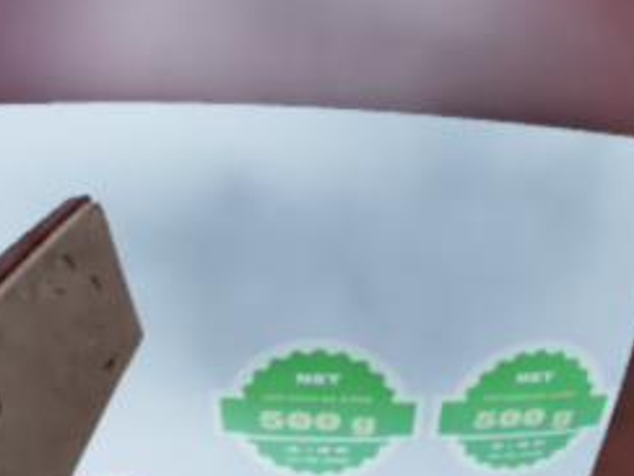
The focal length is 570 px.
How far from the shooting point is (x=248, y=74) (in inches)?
4.74

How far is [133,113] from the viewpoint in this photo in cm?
12.1

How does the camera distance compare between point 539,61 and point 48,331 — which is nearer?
point 48,331

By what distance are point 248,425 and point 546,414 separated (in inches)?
3.39

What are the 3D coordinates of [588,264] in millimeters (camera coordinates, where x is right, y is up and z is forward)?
(69, -7, 133)

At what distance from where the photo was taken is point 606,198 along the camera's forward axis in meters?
0.13

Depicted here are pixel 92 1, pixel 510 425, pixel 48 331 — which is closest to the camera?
pixel 48 331

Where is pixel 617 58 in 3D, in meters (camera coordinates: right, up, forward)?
(0.070, 0.044, 0.117)

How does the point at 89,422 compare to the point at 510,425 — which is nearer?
the point at 89,422

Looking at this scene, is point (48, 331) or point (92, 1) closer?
point (48, 331)

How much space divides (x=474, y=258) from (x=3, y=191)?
0.12 m

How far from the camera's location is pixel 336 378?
0.475 ft

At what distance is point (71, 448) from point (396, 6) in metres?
0.10

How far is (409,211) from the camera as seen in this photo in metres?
0.13

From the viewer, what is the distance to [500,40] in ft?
0.38

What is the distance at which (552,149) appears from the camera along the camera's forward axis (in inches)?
4.85

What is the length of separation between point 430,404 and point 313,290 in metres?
0.05

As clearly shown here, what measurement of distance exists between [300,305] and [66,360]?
8.1 cm

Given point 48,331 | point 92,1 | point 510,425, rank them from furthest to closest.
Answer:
point 510,425, point 92,1, point 48,331

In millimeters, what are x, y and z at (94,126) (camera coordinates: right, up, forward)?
(-52, 25, 122)

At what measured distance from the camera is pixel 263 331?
0.14 m

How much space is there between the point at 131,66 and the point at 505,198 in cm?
9.2

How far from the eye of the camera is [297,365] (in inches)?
5.65
